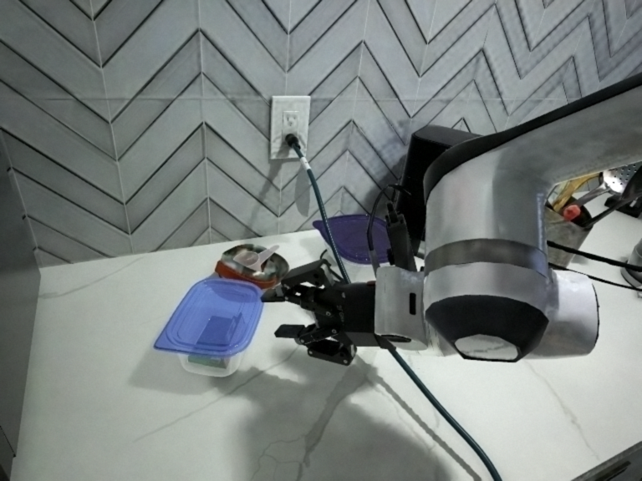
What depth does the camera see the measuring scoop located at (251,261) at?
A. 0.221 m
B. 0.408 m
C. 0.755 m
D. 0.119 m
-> C. 0.755 m
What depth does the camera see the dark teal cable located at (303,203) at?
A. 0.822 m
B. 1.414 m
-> A. 0.822 m
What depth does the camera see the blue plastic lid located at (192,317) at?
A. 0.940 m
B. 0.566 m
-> B. 0.566 m
